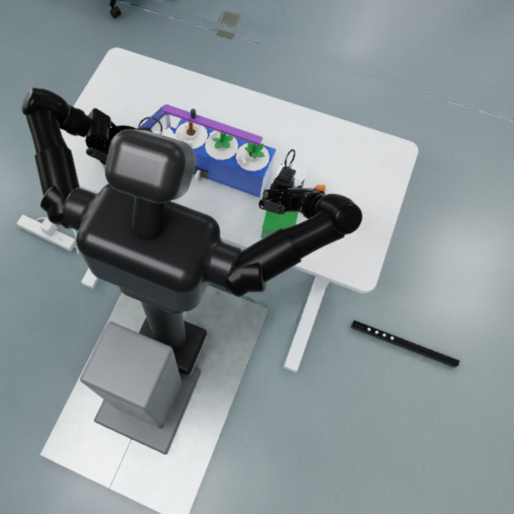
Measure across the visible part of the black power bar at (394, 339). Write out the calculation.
Physical span ≈ 46.3 cm
Edge pixels: (351, 323), (458, 364)
Apparent span = √((458 - 351)² + (364 - 323)²) = 115 px
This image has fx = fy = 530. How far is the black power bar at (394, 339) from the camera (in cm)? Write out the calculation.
Distance = focal length × physical span / apparent span = 530 × 46.3 / 115 = 213.4 cm
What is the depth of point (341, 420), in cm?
220.0
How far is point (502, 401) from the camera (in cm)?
221.6
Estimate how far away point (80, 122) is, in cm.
134.3
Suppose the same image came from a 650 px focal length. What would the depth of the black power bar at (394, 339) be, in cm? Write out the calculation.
Distance = focal length × physical span / apparent span = 650 × 46.3 / 115 = 261.7 cm
